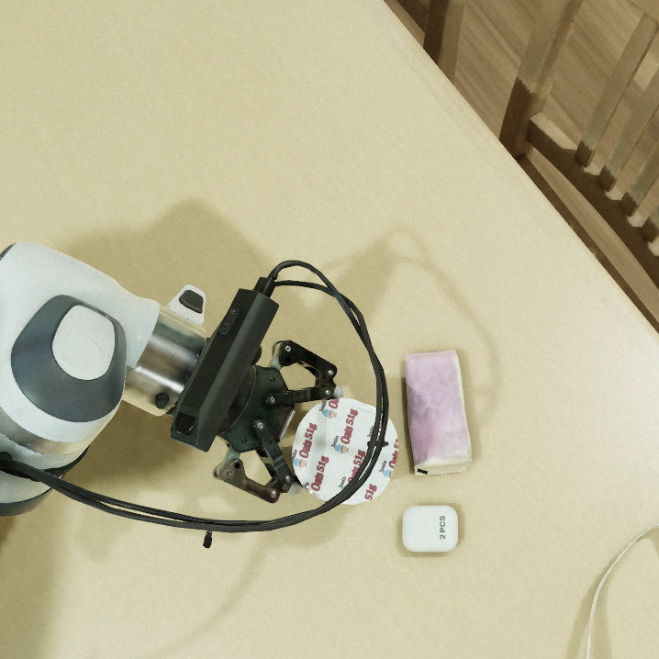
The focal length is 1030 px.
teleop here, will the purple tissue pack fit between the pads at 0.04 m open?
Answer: no
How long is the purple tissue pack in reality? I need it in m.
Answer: The real-world length of the purple tissue pack comes to approximately 0.121 m.
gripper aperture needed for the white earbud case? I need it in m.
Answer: For the white earbud case, the width is 0.054 m.
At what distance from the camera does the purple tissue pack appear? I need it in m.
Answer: From the lens, the purple tissue pack is about 1.017 m away.
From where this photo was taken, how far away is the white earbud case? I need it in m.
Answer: Judging by eye, the white earbud case is 0.984 m from the camera.
